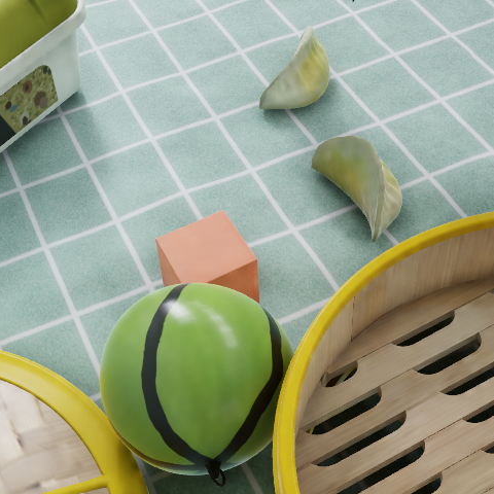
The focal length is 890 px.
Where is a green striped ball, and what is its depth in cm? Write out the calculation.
Position in the image: (209, 348)
Opposite edges: (165, 470), (219, 286)
Span in the image = √((219 − 165)² + (470 − 286)²) = 192 px
True span ≈ 7.1 cm
Distance from the camera = focal length × true span ÷ span in the image = 890 × 7.1 ÷ 192 = 32.9 cm
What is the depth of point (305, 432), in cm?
34.2
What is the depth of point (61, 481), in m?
0.344
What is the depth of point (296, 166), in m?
0.473
